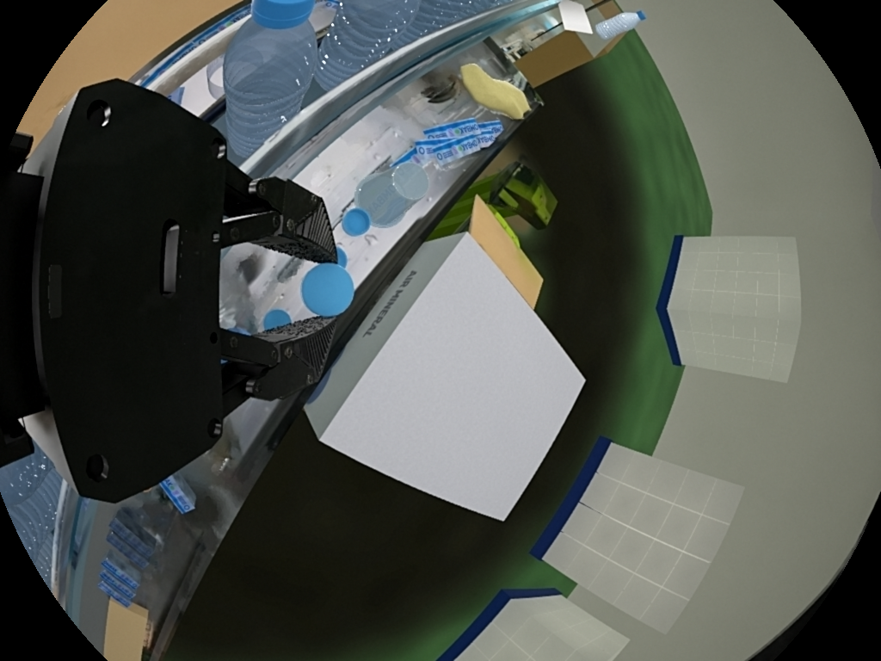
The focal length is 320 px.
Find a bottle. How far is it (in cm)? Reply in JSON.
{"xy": [601, 29], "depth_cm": 63.1}
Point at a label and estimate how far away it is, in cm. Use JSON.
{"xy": [458, 130], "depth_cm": 43.0}
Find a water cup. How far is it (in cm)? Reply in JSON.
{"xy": [382, 200], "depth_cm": 33.3}
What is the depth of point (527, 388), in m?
0.405
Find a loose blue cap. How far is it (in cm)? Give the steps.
Pixel: (329, 289)
Edges: (327, 262), (327, 316)
Size in pixels = 316 − 262 = 54 px
True size ≈ 3.2 cm
Distance from the camera = focal length × true size ÷ size in pixels = 320 × 3.2 ÷ 54 = 19.0 cm
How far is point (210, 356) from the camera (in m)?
0.064
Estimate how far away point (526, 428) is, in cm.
41.4
